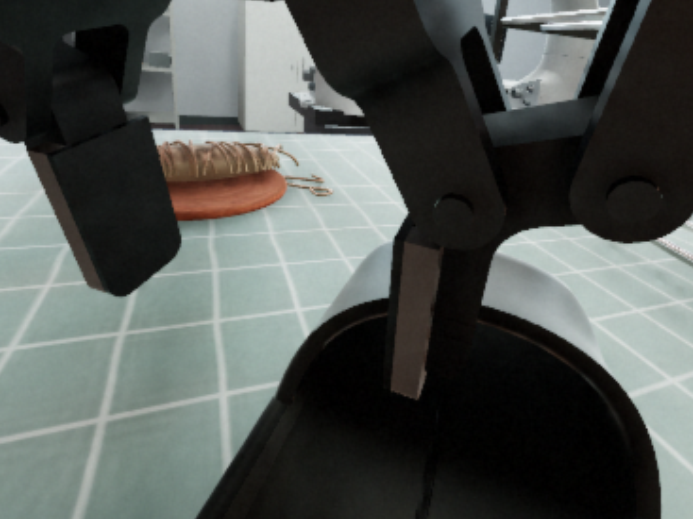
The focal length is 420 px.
Is the spot at [474, 195] further away from the camera than the spot at [135, 59]? Answer: No
Which lies at a shorter distance from the camera: the spot at [318, 153] or the spot at [46, 157]? Answer: The spot at [46, 157]
Range to the spot at [123, 350]? Report lengths in inches. Answer: 8 inches
Which object lies further away from the lens, the spot at [172, 284] or the spot at [227, 472]? Answer: The spot at [172, 284]
